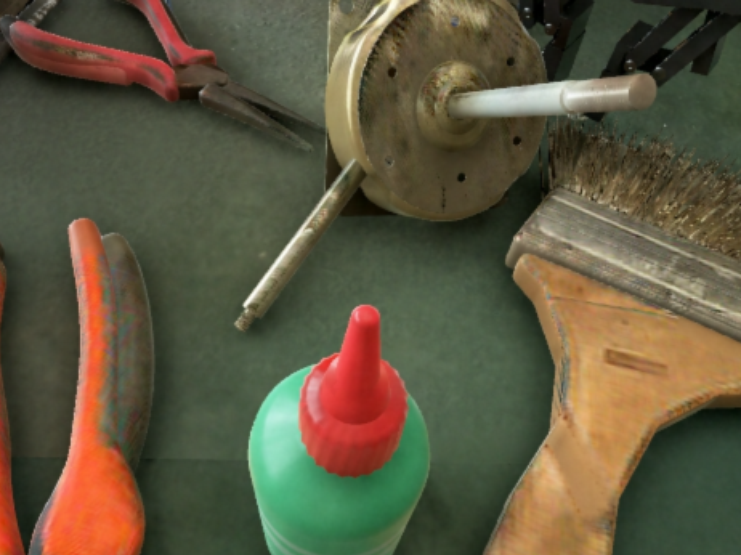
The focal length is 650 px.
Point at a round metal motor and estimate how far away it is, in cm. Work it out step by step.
Location: (380, 133)
Endpoints: (351, 12), (452, 219)
Span in the image = sqrt((452 - 351)**2 + (219 - 12)**2) = 230 px
Real span ~ 7.8 cm
Depth = focal length * real span / span in the image = 650 * 7.8 / 230 = 22.0 cm
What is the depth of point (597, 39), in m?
0.313
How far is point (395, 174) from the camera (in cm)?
21.2
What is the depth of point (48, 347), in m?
0.210
